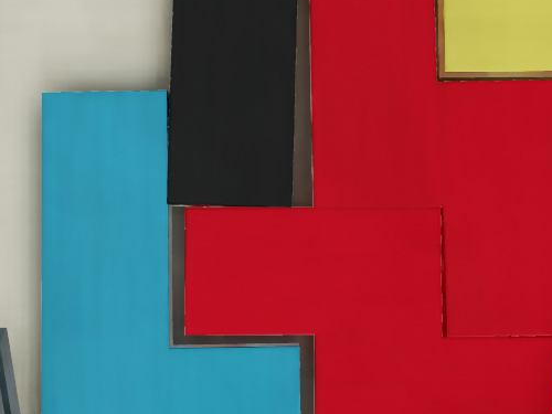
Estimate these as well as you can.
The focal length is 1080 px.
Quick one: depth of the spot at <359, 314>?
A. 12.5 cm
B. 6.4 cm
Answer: A.
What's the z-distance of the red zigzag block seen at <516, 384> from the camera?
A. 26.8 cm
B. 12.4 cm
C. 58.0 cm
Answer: B.
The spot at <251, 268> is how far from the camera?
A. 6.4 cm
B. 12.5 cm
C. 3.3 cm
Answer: B.
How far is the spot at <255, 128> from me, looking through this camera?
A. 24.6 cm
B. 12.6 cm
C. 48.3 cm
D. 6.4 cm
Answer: B.
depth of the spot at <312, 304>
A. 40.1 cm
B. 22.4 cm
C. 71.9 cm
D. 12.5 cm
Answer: D.
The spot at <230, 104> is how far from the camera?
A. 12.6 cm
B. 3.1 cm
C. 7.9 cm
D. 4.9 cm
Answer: A.
